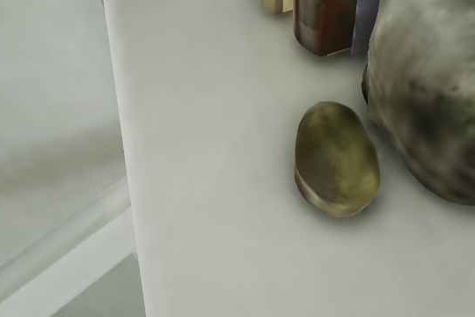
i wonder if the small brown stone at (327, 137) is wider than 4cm Nope
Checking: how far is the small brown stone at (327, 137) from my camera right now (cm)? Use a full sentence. Measured from the camera, the small brown stone at (327, 137) is 14.9cm away.
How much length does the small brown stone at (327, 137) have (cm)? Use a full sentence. Tip to tip, the small brown stone at (327, 137) measures about 3.8cm.
